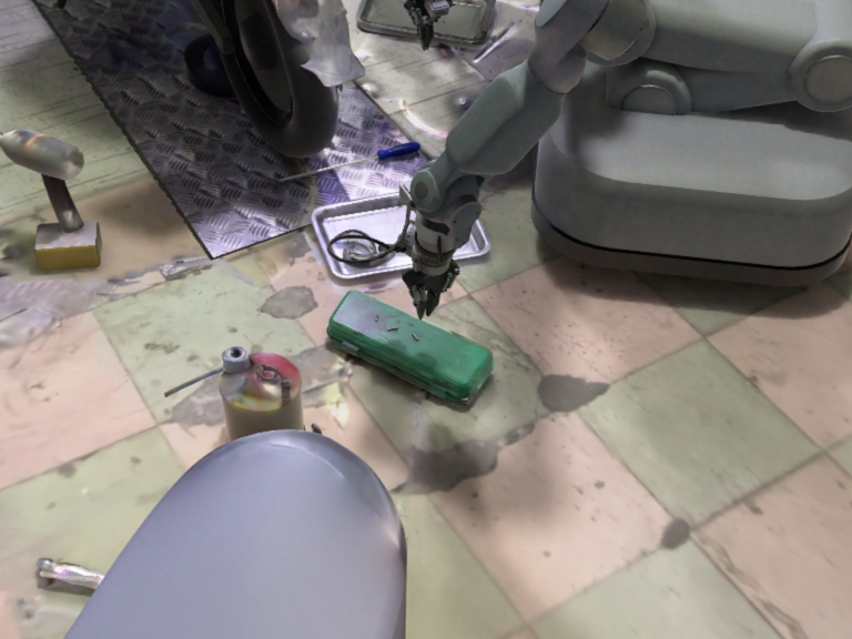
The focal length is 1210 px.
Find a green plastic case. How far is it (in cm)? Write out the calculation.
Position in the image: (353, 330)
Endpoints: (335, 309), (484, 382)
Size in pixels = √((484 - 335)² + (382 - 309)²) = 166 px
Real size ≈ 29.2 cm
Depth = focal length · real size / size in pixels = 1210 · 29.2 / 166 = 212.8 cm
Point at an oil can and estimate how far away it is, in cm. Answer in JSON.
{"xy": [255, 399], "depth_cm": 177.6}
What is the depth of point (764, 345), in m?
2.180
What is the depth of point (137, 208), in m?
2.358
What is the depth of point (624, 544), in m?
1.853
